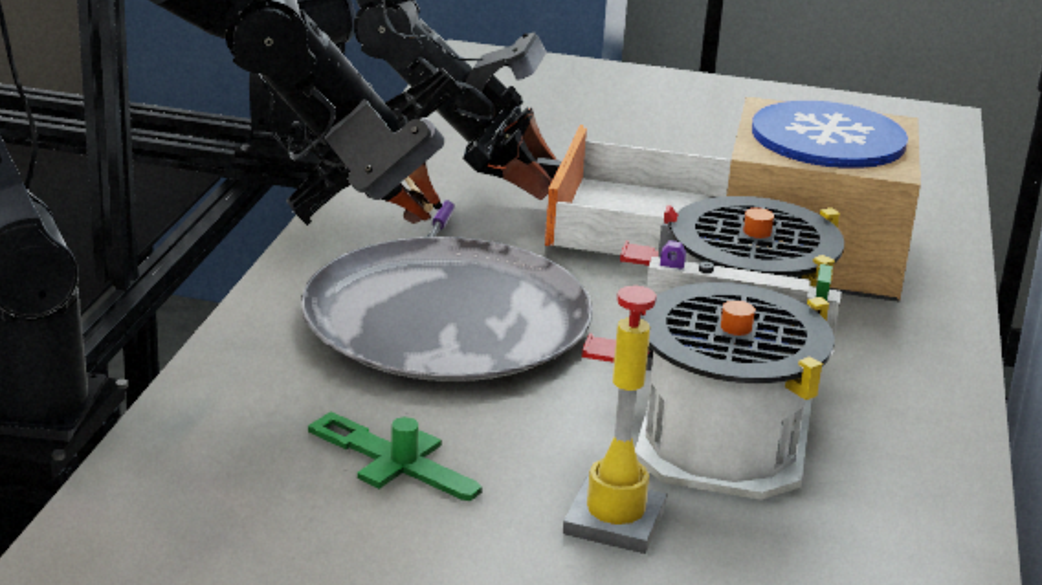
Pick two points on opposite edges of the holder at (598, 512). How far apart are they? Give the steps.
Physical size ≈ 6.4 cm
Edges: (578, 492), (662, 513)
Apparent size = √((662 − 578)² + (513 − 492)²) = 87 px
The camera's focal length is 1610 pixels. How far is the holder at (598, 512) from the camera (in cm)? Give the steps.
Depth = focal length × physical size ÷ apparent size = 1610 × 6.4 ÷ 87 = 118.4 cm
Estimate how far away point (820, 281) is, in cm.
128.0
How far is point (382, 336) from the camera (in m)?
1.402
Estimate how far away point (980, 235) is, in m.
1.668
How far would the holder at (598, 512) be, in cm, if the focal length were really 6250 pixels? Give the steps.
Depth = focal length × physical size ÷ apparent size = 6250 × 6.4 ÷ 87 = 459.8 cm
